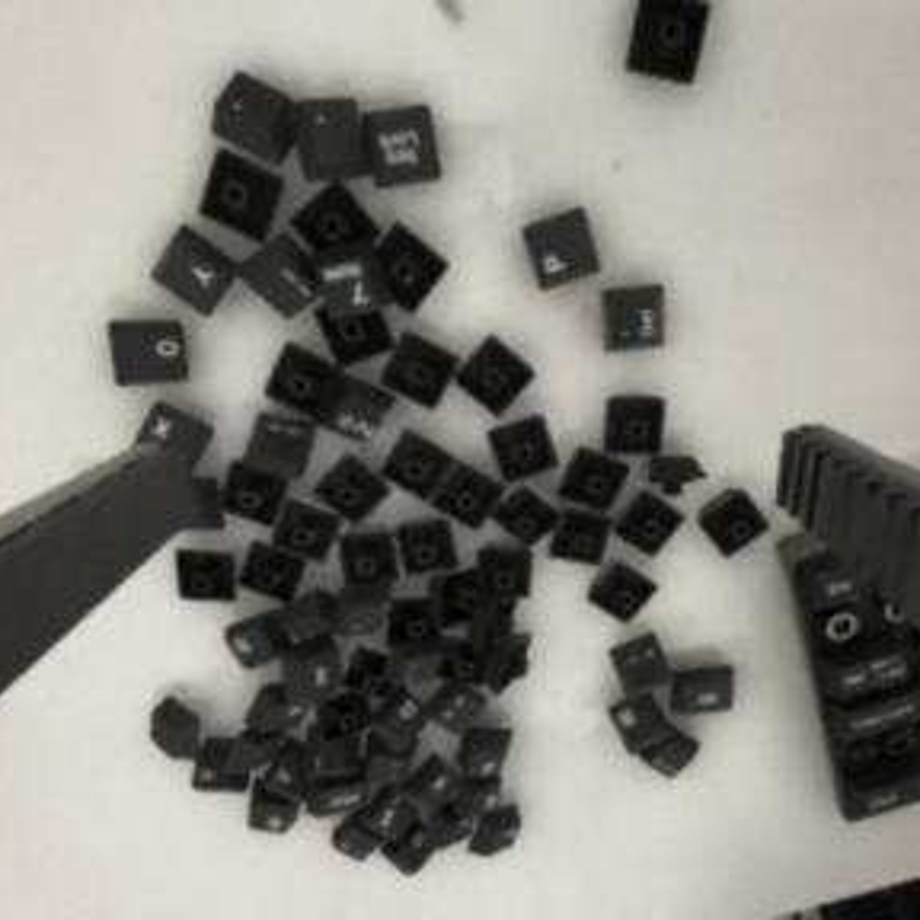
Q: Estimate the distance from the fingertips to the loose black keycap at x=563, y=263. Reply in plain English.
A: From the fingertips, the distance to the loose black keycap at x=563, y=263 comes to 94 mm.
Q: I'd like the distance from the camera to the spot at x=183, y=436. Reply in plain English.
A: From the viewpoint of this photo, the spot at x=183, y=436 is 181 mm away.
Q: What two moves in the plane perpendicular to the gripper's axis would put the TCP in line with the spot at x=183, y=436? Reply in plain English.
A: The sideways and vertical offset from the gripper's axis to the spot at x=183, y=436 is 89 mm left and 18 mm down.
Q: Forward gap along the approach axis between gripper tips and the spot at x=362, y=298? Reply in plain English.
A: The forward distance from the fingertips along the approach axis to the spot at x=362, y=298 is 84 mm.
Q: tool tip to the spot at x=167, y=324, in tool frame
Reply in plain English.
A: To touch the spot at x=167, y=324, the robot must shift its gripper 91 mm left, 13 mm up and 94 mm forward.
